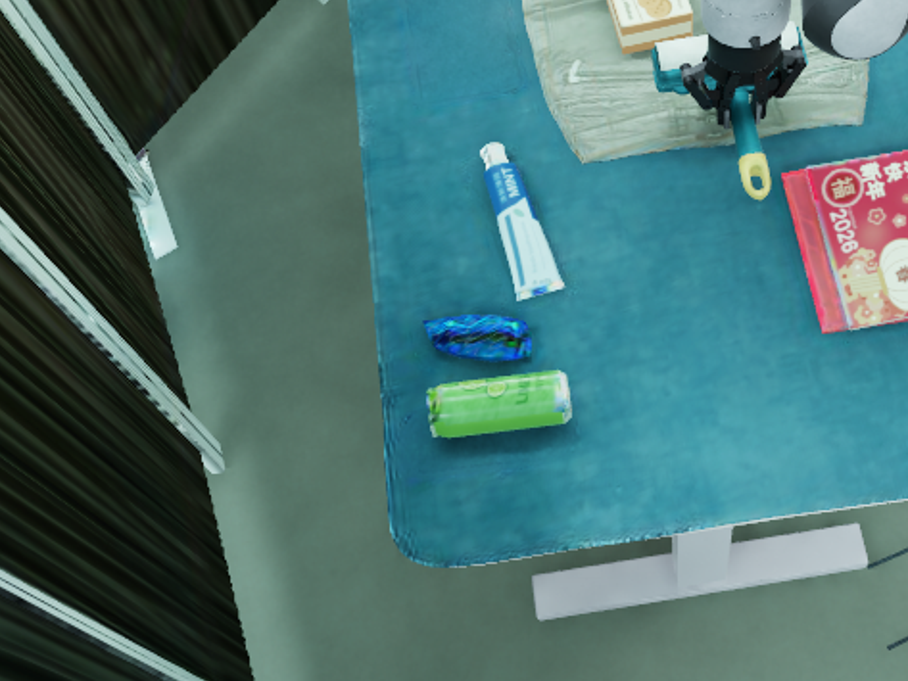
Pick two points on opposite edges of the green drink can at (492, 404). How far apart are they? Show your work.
Real size ≈ 14.9 cm
Endpoints: (428, 413), (569, 395)
Size in pixels = √((569 - 428)² + (413 - 395)²) = 142 px
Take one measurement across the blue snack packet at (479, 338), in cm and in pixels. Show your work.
Real size ≈ 11.2 cm
Endpoints: (430, 338), (531, 338)
Size in pixels = 531 - 430 = 101 px
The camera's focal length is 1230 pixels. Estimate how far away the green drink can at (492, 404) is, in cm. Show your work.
Depth = focal length × real size / size in pixels = 1230 × 14.9 / 142 = 129.1 cm
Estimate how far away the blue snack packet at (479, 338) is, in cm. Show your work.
Depth = focal length × real size / size in pixels = 1230 × 11.2 / 101 = 136.4 cm
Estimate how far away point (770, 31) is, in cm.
119.6
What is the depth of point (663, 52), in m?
1.383
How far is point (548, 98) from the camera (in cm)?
151.2
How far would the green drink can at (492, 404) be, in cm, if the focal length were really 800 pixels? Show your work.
Depth = focal length × real size / size in pixels = 800 × 14.9 / 142 = 83.9 cm
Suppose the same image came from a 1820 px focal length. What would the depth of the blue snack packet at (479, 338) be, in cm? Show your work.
Depth = focal length × real size / size in pixels = 1820 × 11.2 / 101 = 201.8 cm
